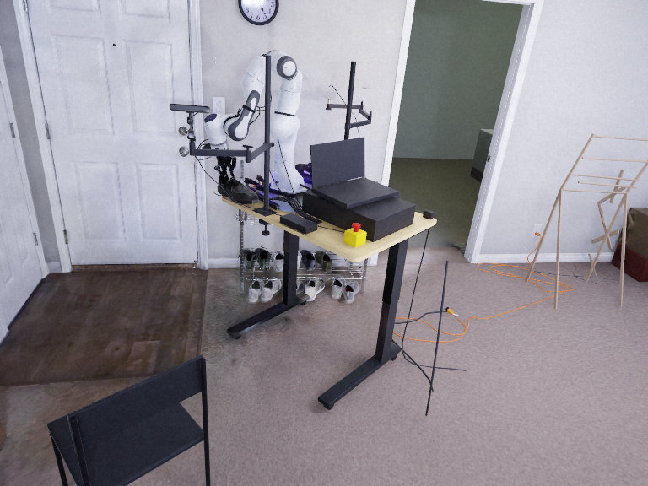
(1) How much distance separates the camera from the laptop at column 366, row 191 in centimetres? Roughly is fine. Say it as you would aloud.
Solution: two hundred twenty-eight centimetres
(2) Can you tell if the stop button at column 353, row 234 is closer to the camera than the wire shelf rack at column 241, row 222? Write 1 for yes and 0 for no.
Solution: 1
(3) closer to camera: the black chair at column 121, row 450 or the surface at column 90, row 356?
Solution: the black chair at column 121, row 450
